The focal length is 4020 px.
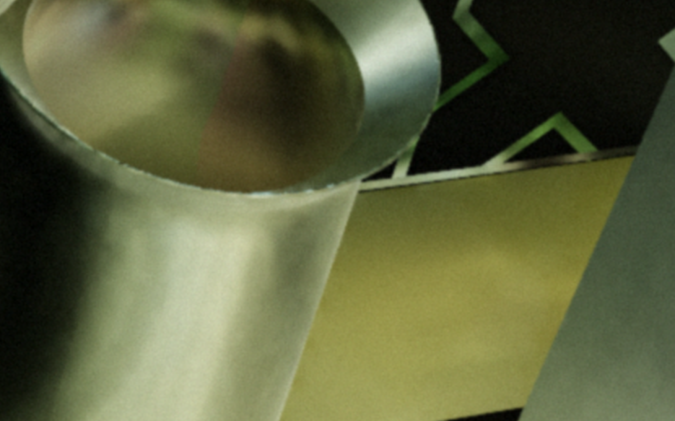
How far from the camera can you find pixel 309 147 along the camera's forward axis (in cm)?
115.1

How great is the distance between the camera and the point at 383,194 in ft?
4.36

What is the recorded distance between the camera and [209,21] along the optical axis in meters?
1.15

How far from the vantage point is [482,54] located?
130.0 cm

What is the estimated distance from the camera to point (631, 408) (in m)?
1.16

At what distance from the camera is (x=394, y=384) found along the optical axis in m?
1.27

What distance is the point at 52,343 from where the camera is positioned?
1.10 metres

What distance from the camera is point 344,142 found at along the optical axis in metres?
1.13

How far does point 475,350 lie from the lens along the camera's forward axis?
4.227ft
